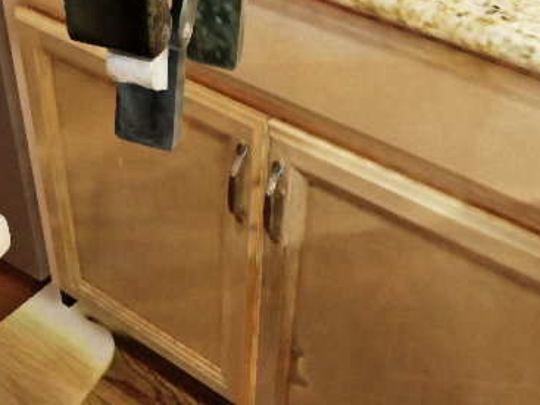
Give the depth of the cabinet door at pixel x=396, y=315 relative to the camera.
988 mm
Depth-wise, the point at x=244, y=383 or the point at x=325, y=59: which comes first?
The point at x=325, y=59
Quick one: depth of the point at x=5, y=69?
1212 mm
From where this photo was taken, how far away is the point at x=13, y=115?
1269 mm
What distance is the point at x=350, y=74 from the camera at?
821 mm
